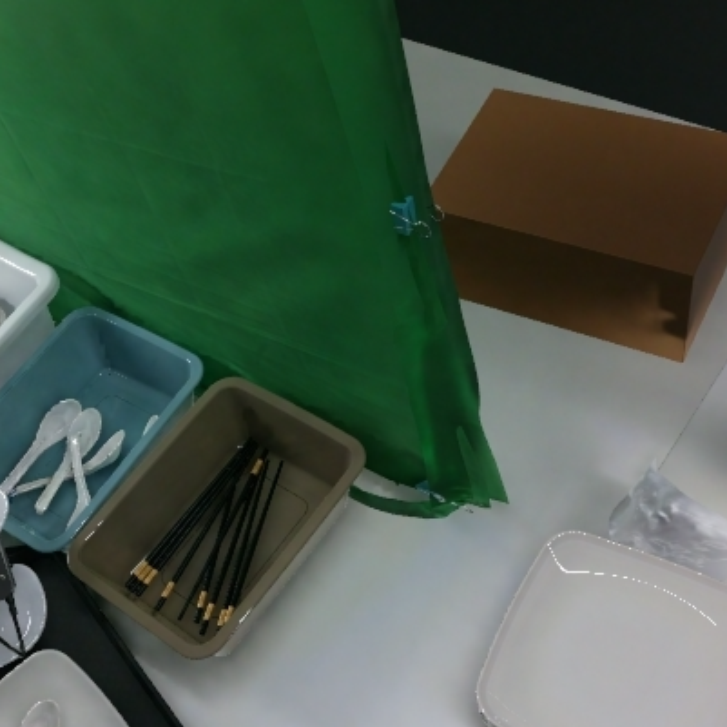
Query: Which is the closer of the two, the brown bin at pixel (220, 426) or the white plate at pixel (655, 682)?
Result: The white plate
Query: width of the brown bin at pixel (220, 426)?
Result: 0.31 metres
